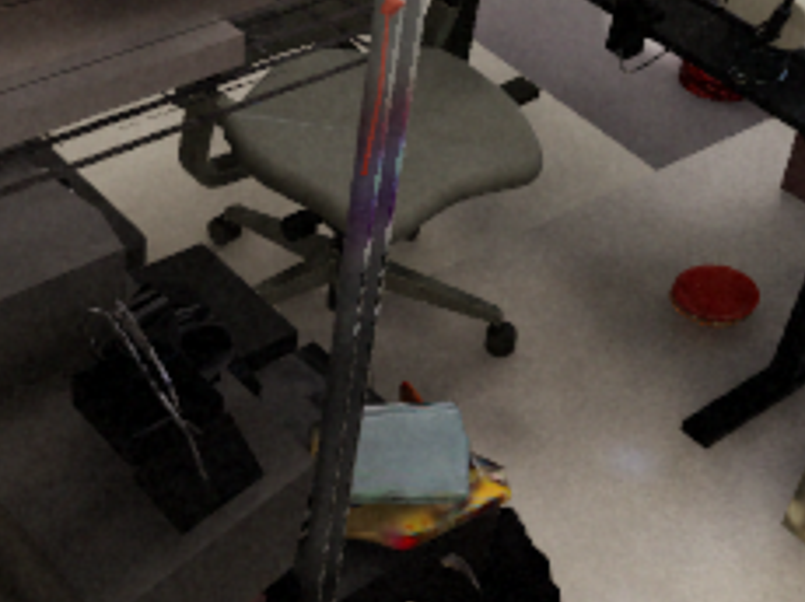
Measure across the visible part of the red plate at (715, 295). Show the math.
Real size: about 17.9 cm
Edge pixels: (672, 294), (759, 294)
Size in the image = 759 - 672 = 87 px
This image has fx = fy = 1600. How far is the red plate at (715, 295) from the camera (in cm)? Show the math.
Depth = focal length * real size / size in the image = 1600 * 17.9 / 87 = 329.2 cm
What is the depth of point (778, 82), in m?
2.615
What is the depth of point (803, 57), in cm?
265.0
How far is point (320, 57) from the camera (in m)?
2.898
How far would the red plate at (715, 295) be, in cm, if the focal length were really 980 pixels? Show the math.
Depth = focal length * real size / size in the image = 980 * 17.9 / 87 = 201.6 cm
